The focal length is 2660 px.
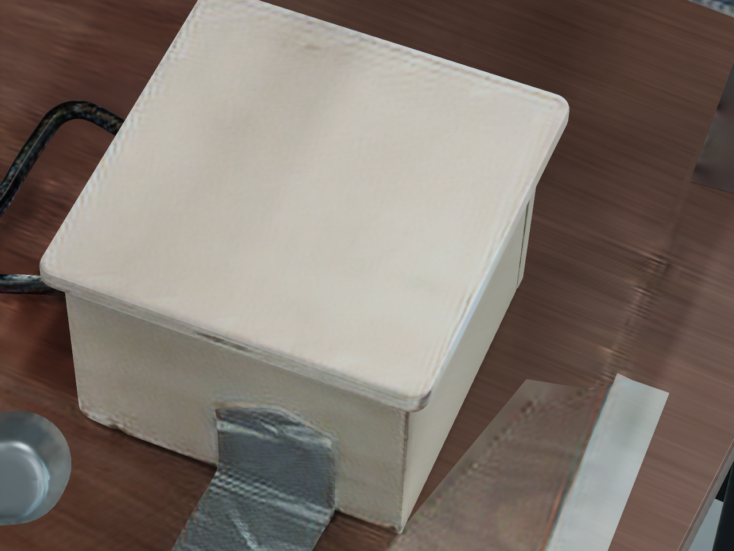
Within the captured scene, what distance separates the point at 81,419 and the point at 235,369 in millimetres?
101

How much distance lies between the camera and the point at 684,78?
46.09 inches

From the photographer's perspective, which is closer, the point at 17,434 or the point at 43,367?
the point at 17,434

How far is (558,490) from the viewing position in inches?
40.97

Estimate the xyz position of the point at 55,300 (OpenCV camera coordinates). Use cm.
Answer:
(-12.8, 1.0, 109.1)

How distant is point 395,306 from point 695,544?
0.91m

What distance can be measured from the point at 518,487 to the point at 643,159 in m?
0.18

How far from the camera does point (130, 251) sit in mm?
974

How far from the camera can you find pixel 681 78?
117.1 centimetres

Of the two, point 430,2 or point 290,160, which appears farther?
point 430,2

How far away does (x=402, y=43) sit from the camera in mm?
1180

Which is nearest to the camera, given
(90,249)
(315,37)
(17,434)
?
(17,434)

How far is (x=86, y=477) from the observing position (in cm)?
104.0

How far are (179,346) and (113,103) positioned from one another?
202mm

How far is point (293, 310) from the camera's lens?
3.148 ft

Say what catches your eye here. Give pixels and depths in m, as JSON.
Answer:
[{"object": "wooden drawer box", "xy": [286, 173], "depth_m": 0.997}]

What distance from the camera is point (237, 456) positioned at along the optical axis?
102.8 cm

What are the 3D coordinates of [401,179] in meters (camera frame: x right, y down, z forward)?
(0.013, -0.036, 0.997)
